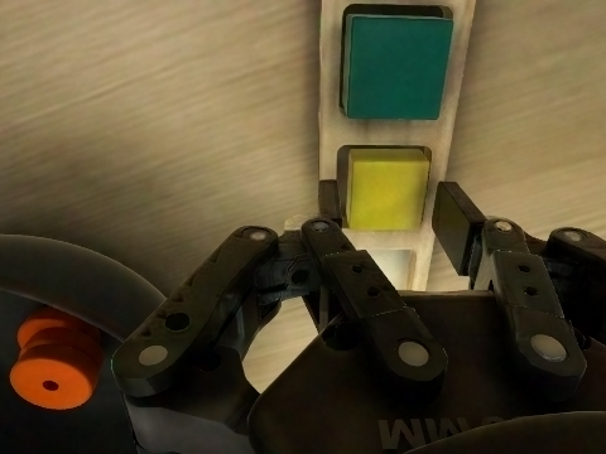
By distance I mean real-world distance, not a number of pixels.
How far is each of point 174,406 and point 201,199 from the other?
0.128 meters

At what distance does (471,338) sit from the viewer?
0.086m

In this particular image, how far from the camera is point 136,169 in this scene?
0.189 meters

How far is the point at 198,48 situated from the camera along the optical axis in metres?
0.164

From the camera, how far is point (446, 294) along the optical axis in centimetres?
9.8

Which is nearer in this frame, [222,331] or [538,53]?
[222,331]

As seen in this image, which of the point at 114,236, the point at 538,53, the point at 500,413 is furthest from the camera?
the point at 114,236

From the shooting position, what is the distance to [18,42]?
16.5 centimetres

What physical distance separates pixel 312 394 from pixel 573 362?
46 millimetres

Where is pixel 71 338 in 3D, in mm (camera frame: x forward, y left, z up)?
(210, 114, -55)

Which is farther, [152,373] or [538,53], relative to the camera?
[538,53]

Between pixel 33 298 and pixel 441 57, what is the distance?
0.516 feet

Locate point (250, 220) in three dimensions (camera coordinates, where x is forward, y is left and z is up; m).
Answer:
(0.201, 0.025, 0.003)

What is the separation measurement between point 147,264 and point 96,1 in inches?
4.61

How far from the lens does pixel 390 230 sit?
186 millimetres

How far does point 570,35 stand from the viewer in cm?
15.9

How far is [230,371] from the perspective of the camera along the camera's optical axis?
8.5 cm

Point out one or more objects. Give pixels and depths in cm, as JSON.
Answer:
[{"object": "orange ring", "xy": [38, 380], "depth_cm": 20.5}, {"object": "green block", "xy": [402, 86], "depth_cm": 14.3}]
